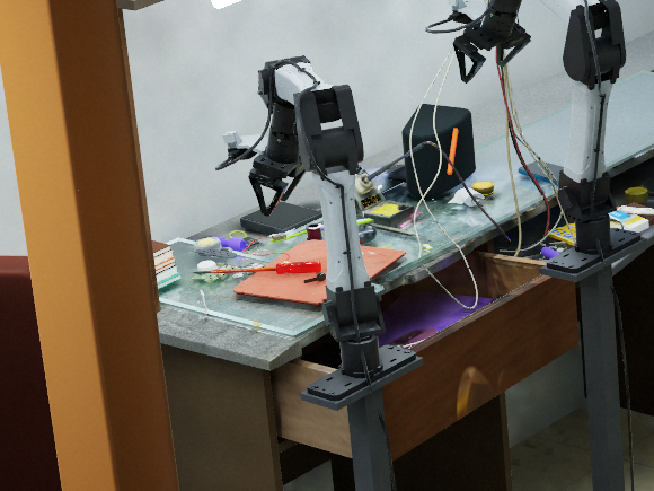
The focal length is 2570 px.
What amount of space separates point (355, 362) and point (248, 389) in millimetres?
395

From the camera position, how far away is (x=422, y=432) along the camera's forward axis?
4452mm

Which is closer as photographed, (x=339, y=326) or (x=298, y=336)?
(x=339, y=326)

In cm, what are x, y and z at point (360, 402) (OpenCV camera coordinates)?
(5.4, 25.4, 417.5)

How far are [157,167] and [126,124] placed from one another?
2.07m

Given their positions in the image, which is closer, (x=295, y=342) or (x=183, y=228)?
(x=295, y=342)

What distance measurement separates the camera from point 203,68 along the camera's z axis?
490.1 centimetres

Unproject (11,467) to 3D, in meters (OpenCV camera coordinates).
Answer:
(-0.499, 0.352, 4.084)

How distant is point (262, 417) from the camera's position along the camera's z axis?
448.5cm

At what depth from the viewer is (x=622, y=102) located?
5455mm

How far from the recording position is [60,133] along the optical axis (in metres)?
2.74

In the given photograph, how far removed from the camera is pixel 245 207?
5053 mm

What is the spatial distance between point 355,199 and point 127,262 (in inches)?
82.37

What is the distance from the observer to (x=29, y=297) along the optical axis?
400.6 centimetres

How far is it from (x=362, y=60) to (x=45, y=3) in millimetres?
2576

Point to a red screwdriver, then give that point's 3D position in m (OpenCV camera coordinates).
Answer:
[283,266], at (-0.079, 0.039, 4.651)

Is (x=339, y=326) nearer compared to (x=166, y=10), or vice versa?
(x=339, y=326)

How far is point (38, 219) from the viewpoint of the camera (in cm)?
281.2
